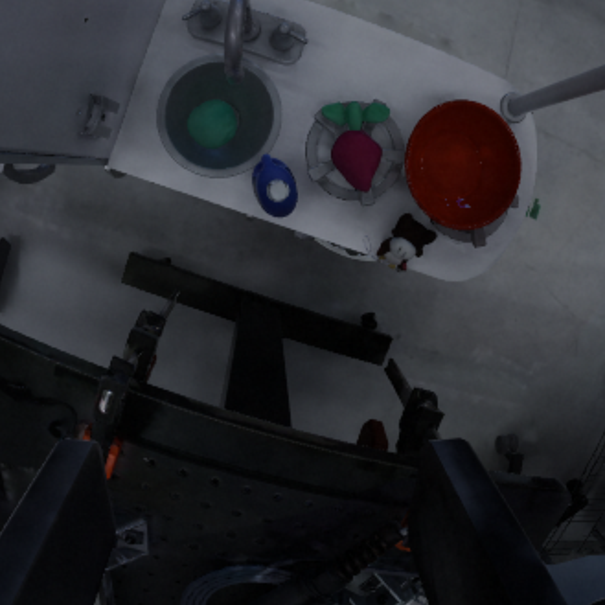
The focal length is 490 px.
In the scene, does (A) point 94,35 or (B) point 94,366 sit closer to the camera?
(B) point 94,366

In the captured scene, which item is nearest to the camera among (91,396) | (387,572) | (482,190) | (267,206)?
(91,396)

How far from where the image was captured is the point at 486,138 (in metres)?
0.58

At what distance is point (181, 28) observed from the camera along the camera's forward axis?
55.1 cm

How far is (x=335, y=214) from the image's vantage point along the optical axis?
0.63m

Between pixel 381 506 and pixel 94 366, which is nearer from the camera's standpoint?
pixel 94 366

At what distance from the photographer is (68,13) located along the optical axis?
32.3cm

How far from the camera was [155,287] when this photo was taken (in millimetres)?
996

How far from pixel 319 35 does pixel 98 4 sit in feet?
1.00

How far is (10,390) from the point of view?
0.34m

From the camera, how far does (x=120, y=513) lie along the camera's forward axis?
358 millimetres

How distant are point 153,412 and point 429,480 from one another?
1.030 ft

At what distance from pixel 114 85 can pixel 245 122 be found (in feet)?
0.66

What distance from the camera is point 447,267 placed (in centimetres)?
66.3

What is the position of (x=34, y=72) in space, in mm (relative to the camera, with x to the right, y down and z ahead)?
(-214, -178, 314)

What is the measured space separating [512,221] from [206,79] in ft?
1.57

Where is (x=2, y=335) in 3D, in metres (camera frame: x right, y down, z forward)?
(-0.231, 0.034, 0.330)
